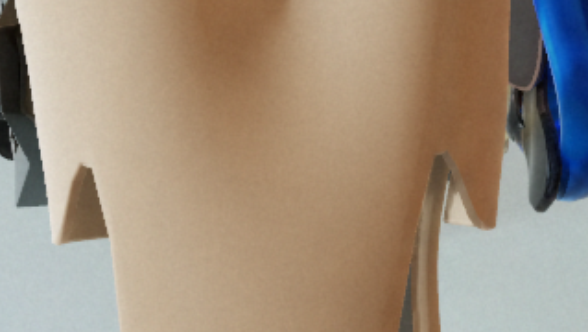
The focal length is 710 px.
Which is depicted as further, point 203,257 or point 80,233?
point 80,233

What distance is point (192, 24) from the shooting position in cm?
10.8

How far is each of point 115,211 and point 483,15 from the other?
63 millimetres

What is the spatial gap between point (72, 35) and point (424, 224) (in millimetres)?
64

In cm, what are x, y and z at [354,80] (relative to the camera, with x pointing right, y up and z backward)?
(0.9, 1.2, -10.3)

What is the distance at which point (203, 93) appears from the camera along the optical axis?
0.336 feet

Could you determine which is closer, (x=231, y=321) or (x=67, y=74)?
(x=231, y=321)

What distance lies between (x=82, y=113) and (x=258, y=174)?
1.13 inches

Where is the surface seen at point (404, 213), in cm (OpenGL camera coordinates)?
(1.4, -0.6, -9.2)

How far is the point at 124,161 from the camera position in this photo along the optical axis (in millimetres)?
99

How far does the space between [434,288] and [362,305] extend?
3.3cm

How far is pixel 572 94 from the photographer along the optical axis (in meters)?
0.504

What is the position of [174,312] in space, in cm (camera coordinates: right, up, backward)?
(-1.4, -1.8, -8.8)

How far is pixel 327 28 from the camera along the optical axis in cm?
10.9

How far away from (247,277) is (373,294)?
0.051ft

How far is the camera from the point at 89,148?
0.102 metres

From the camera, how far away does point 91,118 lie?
0.104m

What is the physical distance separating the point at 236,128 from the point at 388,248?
0.027m

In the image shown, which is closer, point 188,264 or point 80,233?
point 188,264

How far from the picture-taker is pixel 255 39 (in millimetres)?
109

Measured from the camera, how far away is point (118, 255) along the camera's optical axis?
9.3 centimetres
